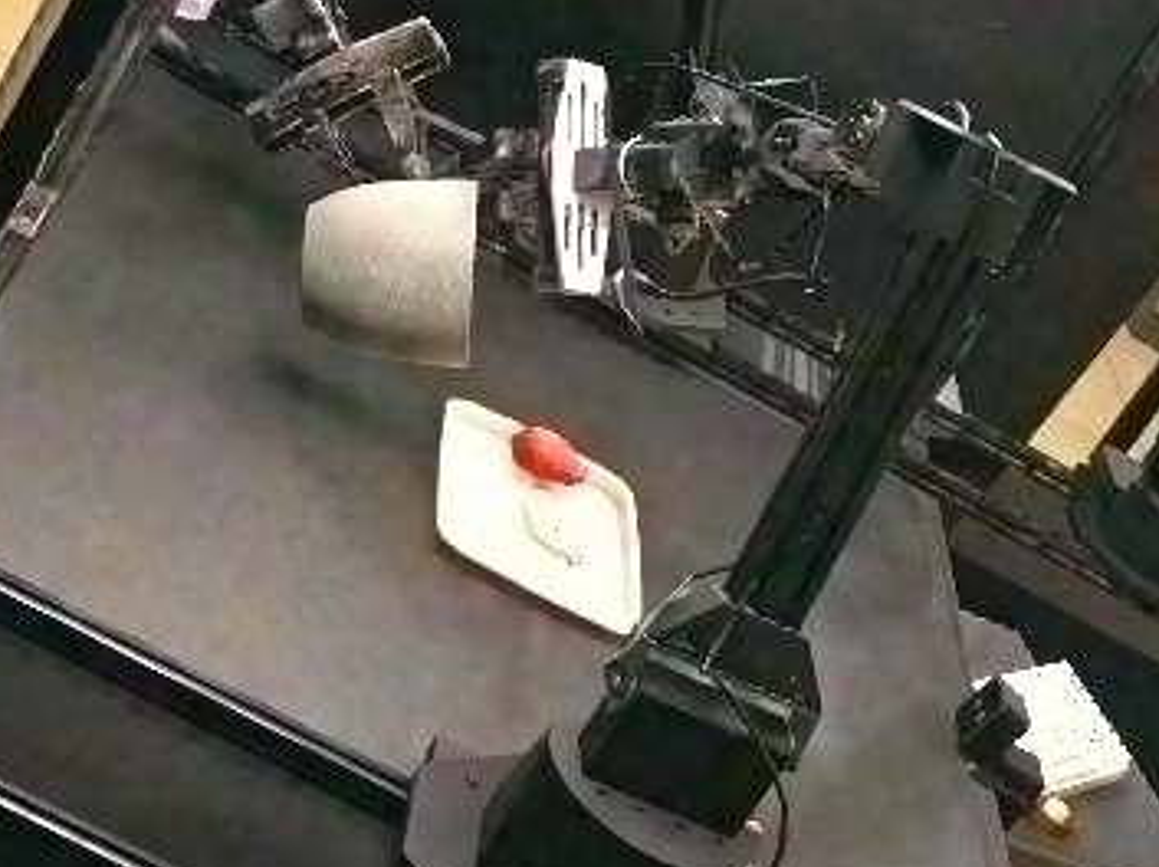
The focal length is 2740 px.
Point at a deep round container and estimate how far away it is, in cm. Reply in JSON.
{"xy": [375, 287], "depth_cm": 174.5}
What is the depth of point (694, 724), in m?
1.35
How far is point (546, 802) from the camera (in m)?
1.36
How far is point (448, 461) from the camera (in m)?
1.82
